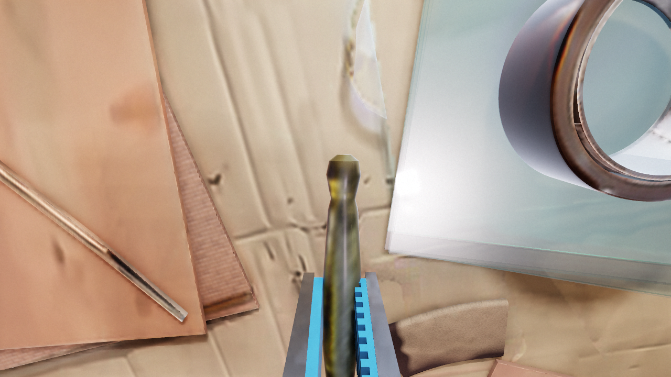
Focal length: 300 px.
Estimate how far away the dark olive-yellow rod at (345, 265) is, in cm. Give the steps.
Physical size: about 1.2 cm
Endpoints: (323, 265), (361, 266)
Apparent size = sqrt((361 - 323)^2 + (266 - 265)^2) = 38 px
Distance = focal length * physical size / apparent size = 300 * 1.2 / 38 = 9.5 cm
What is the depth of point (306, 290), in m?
0.09
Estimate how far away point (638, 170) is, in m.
0.13
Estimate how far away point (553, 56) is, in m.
0.12
